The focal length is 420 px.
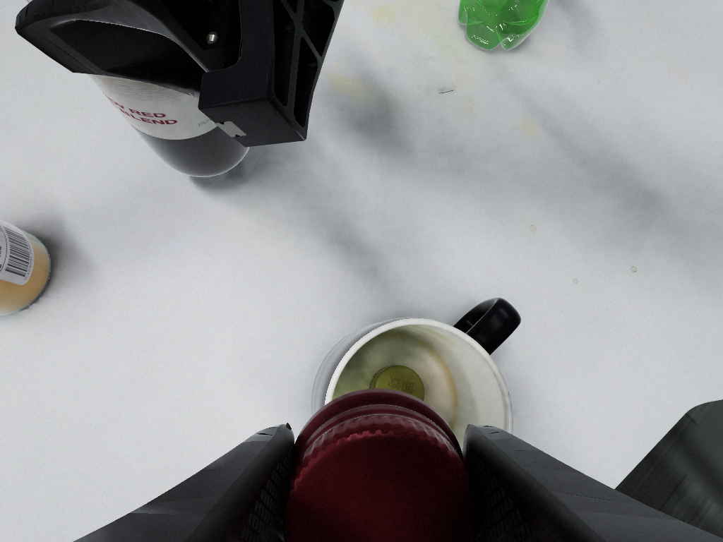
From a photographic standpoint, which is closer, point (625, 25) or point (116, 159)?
point (116, 159)

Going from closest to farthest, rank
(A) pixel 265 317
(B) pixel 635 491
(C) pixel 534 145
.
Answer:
(A) pixel 265 317 → (C) pixel 534 145 → (B) pixel 635 491

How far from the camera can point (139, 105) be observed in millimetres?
175

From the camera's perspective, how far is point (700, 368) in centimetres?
28.9

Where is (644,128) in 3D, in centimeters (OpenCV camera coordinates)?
(22.1, -11.2, 32.9)

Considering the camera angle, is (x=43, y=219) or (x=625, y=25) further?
(x=625, y=25)

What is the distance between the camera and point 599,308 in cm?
29.2

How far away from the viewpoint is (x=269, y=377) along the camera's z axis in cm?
26.1

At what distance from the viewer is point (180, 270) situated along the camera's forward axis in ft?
0.888

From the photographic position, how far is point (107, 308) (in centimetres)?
26.1

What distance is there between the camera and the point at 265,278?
0.275 m

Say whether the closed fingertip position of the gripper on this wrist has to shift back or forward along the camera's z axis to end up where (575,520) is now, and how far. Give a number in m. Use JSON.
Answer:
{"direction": "back", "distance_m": 0.038}

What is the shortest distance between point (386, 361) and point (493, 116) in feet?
0.661

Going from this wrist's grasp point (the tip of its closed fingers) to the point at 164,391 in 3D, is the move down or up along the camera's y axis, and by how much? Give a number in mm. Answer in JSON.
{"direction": "down", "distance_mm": 35}

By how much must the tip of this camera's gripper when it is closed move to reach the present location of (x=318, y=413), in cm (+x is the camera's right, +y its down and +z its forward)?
(-1.0, -1.3, -0.6)

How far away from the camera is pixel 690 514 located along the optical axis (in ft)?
3.261

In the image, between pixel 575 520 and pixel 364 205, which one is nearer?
pixel 575 520

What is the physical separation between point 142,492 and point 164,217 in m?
0.166

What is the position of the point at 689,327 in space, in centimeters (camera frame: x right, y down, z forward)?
(23.0, 4.0, 29.5)

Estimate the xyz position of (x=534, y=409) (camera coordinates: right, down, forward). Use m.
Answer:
(0.112, 0.090, 0.272)

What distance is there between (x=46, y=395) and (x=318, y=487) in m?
0.262

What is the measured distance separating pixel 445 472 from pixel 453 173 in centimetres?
26.9

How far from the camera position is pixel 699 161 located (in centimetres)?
32.7

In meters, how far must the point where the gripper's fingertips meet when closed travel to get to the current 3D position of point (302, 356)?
0.193

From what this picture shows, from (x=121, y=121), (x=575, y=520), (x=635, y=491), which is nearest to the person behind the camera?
(x=575, y=520)

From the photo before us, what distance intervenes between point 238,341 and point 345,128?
6.52 inches

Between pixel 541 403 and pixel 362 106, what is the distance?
0.239 meters
